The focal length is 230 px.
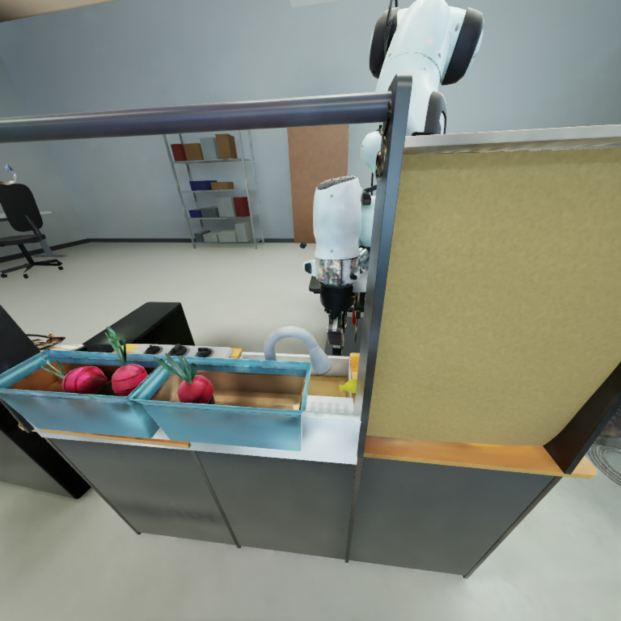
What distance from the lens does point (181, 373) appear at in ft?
1.12

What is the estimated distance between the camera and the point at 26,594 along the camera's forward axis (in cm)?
66.0

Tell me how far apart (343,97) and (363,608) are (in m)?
1.08

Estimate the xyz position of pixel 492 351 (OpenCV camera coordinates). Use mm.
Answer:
(253, 57, 322)

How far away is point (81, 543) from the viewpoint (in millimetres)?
752

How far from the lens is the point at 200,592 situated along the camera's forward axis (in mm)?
655

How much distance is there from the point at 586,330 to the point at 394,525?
22.45 inches

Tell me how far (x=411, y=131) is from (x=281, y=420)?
514 mm

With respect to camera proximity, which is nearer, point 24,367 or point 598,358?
point 598,358

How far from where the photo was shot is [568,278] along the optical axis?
0.27 meters

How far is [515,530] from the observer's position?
751mm

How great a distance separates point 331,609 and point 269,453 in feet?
1.89

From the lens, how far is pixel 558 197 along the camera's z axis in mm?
232

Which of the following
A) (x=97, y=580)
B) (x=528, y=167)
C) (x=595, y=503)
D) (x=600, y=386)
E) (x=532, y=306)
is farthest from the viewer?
(x=595, y=503)

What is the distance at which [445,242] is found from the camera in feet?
0.86

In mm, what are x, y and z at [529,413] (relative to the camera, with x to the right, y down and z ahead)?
(355, 167, 375)

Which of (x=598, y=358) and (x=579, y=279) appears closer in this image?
(x=579, y=279)

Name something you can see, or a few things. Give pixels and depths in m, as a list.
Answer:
- tap [313, 348]: 0.410 m
- red radish [77, 381]: 0.389 m
- blue planter [270, 417]: 0.336 m
